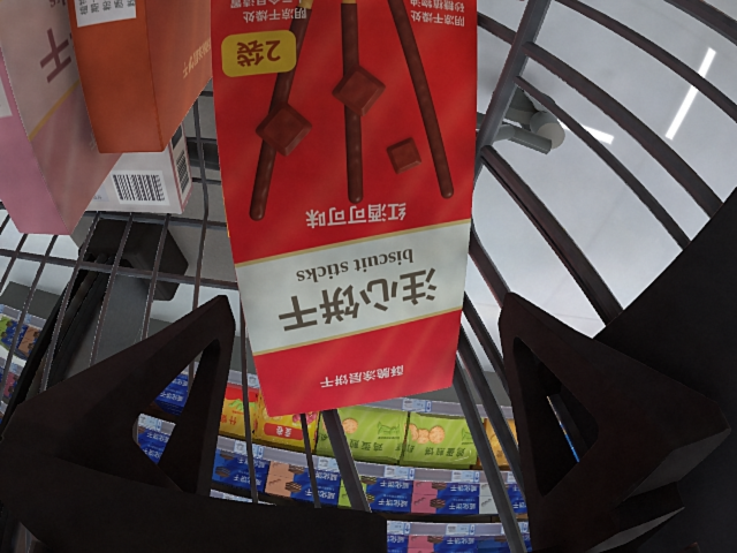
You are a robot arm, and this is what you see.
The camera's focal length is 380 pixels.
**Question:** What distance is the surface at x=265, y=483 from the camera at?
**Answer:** 98.8 cm

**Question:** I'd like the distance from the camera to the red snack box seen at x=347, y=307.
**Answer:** 12.8 cm

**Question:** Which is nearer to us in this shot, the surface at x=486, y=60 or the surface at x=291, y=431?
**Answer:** The surface at x=486, y=60

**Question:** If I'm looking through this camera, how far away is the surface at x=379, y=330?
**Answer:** 13.6 cm

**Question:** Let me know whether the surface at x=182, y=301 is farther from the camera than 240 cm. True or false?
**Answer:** False

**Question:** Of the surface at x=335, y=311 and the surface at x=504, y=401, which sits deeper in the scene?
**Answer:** The surface at x=504, y=401

